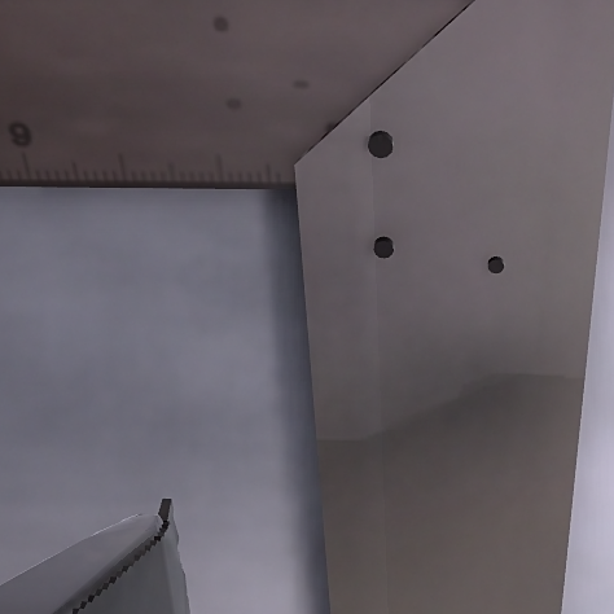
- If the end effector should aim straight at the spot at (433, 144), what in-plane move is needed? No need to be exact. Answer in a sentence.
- Slide 1 centimetre to the left and 3 centimetres up.
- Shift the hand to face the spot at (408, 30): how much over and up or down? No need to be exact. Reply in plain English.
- 1 centimetre to the left and 4 centimetres up in the gripper's own frame.
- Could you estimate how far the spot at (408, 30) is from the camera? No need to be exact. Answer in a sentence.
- The depth is 11 centimetres.
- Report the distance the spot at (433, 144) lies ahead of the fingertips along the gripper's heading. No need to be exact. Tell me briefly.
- Close to 3 centimetres.
